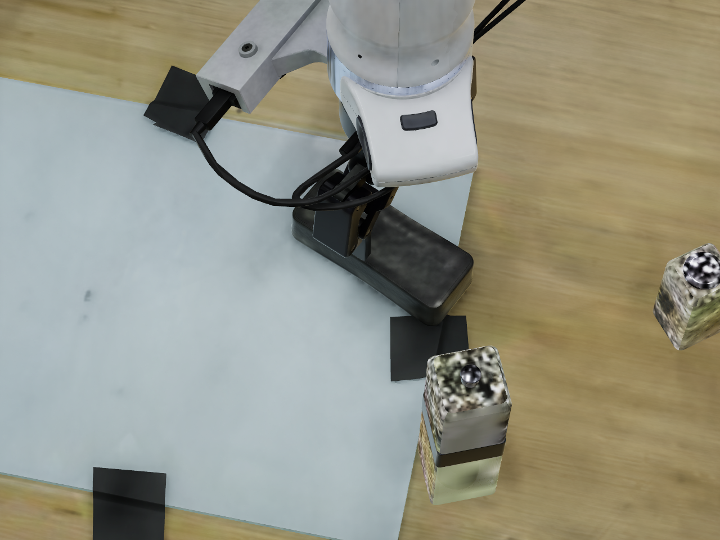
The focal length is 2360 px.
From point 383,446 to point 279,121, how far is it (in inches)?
10.49

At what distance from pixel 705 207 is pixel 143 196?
40.3cm

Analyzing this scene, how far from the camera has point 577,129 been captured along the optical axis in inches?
67.78

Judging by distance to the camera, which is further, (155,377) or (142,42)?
(142,42)

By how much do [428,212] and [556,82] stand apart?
0.481 ft

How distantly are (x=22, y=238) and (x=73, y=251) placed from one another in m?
0.04

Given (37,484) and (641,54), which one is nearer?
(37,484)

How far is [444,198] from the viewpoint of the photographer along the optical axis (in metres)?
1.69

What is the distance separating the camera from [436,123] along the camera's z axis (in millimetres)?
1391

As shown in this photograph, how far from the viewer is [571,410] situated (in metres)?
1.62

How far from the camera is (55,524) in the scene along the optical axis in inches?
62.23

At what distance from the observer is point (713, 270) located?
1.58 metres

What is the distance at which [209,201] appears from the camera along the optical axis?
1.69 meters

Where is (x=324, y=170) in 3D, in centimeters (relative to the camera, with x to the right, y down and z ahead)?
(-2.1, -6.0, 142.8)

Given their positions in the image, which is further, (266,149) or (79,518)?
(266,149)

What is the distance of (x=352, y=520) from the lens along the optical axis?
1.58 metres

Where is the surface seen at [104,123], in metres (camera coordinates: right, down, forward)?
(-0.185, -0.106, 1.712)
